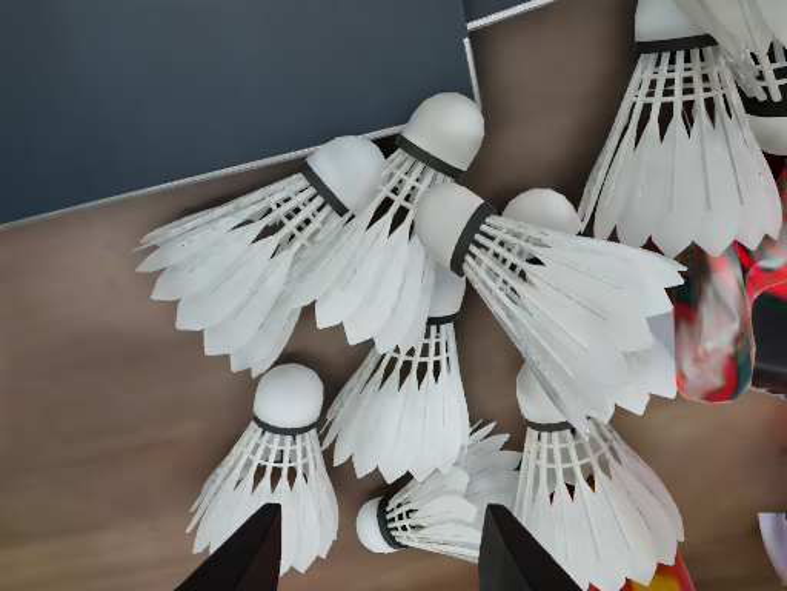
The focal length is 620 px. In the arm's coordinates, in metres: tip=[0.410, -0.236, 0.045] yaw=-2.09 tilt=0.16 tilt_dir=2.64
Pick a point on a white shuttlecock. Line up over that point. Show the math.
White shuttlecock: at (297, 413)
Going straight down, the gripper lands at: (394, 274)
Error right in the image ~ -0.032 m
Error up in the image ~ -0.068 m
Image right, in the arm's axes = (cos(yaw), sin(yaw)) = (cos(-2.09), sin(-2.09)) = (-0.496, -0.868)
Image up, in the arm's axes = (-sin(yaw), cos(yaw)) = (0.868, -0.496)
Move = error right * image right + error up * image up = -0.032 * (-0.496, -0.868) + (-0.068) * (0.868, -0.496) = (-0.043, 0.062) m
Target = tip + move = (0.410, -0.236) + (-0.043, 0.062) = (0.367, -0.174) m
Distance to move = sqrt((-0.043)**2 + 0.062**2) = 0.075 m
Lined up before the move (within 0.02 m)? 0.075 >= 0.02, so no
